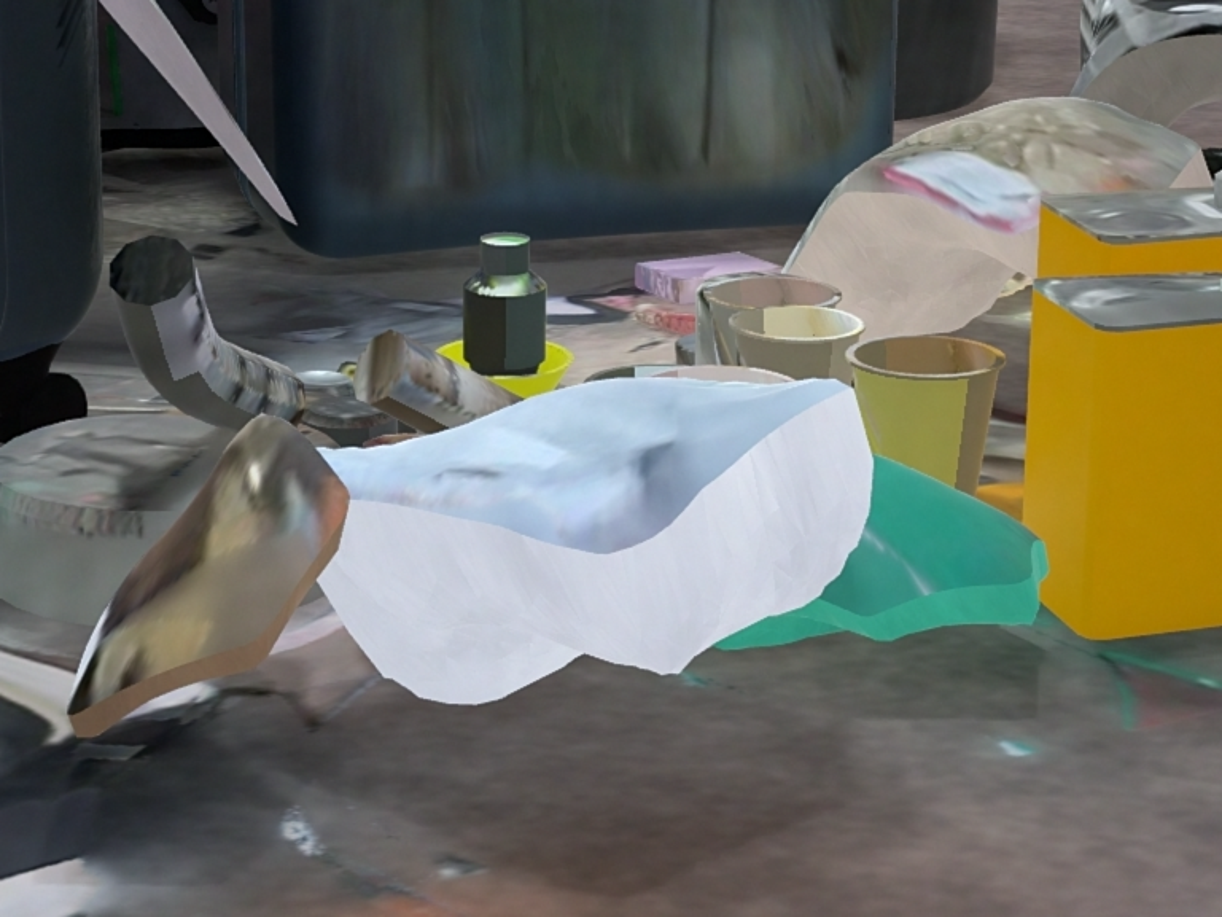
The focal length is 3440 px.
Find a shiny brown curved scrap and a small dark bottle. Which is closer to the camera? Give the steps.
Shiny brown curved scrap: at (247, 519), depth ≈ 153.0 cm
Small dark bottle: at (513, 335), depth ≈ 215.0 cm
Depths: 153.0 < 215.0
Closer: shiny brown curved scrap
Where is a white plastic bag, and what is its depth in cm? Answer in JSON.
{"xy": [443, 521], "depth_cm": 152.7}
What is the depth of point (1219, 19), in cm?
223.2
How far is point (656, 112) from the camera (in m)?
2.51
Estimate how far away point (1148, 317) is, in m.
1.72
